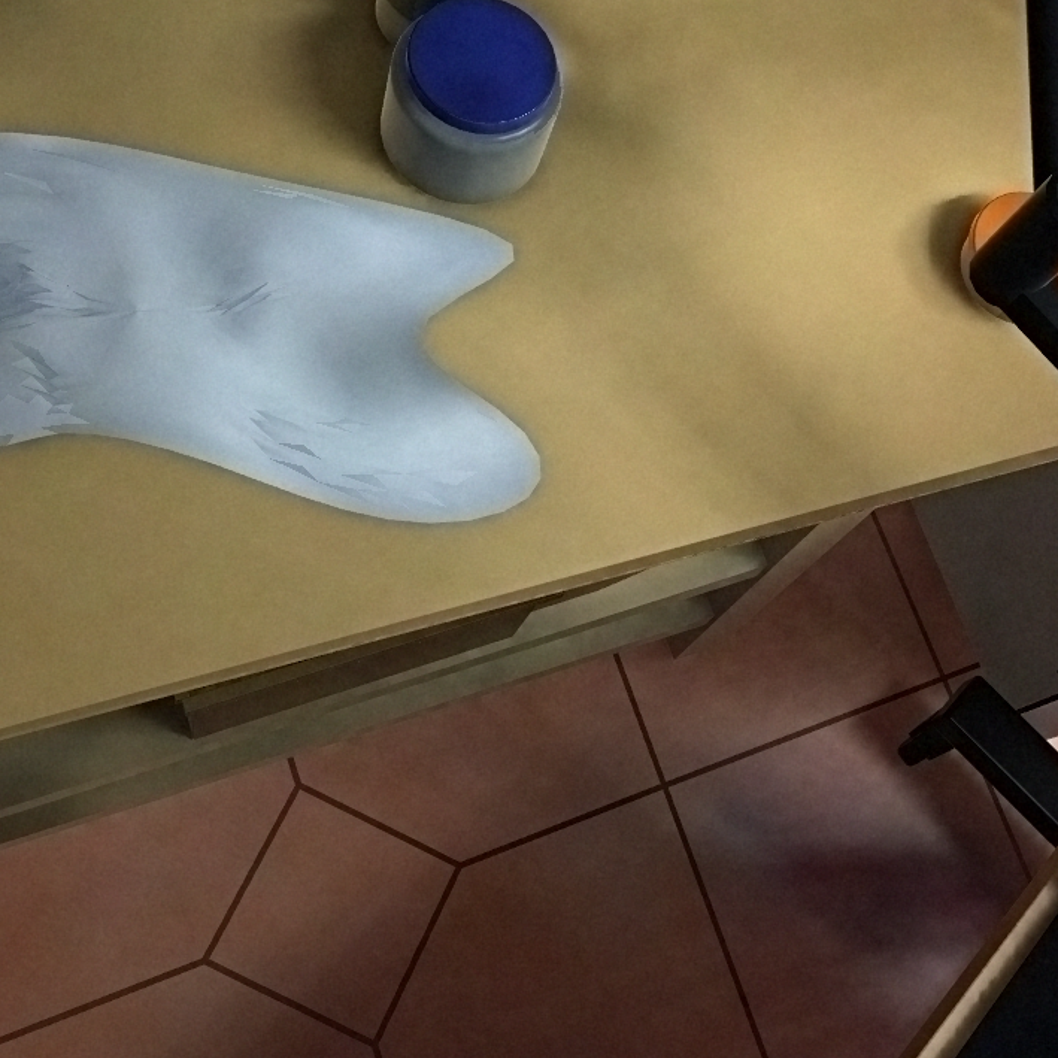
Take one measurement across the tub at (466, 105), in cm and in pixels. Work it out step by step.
Physical span ≈ 8.8 cm
Edge pixels: (386, 84), (556, 115)
Span in the image = √((556 - 386)² + (115 - 84)²) = 173 px
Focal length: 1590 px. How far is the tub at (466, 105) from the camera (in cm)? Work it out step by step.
Distance = focal length · physical span / span in the image = 1590 · 8.8 / 173 = 80.9 cm
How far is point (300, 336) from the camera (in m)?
0.795
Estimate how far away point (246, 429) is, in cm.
77.4
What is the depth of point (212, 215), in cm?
80.7
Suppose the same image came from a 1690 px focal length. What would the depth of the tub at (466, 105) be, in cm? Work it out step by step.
Distance = focal length · physical span / span in the image = 1690 · 8.8 / 173 = 86.0 cm
